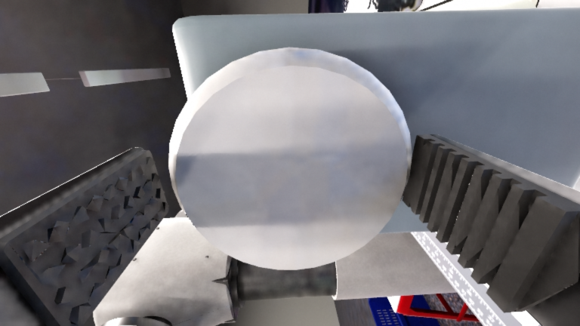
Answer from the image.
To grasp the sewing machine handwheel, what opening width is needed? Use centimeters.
6.7 cm

